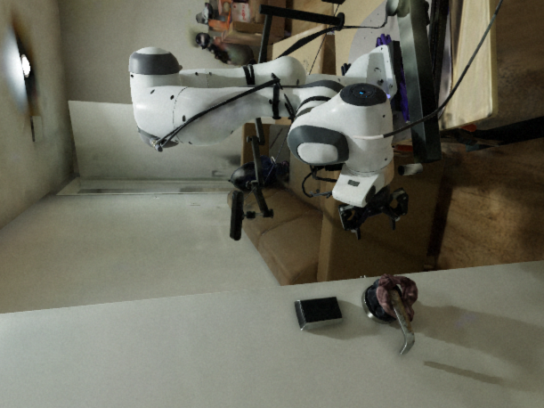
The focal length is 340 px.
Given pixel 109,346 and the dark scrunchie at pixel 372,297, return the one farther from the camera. The dark scrunchie at pixel 372,297
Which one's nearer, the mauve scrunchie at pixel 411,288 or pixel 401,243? The mauve scrunchie at pixel 411,288
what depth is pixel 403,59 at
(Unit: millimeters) 422 mm
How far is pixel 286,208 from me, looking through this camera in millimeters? 2486 mm
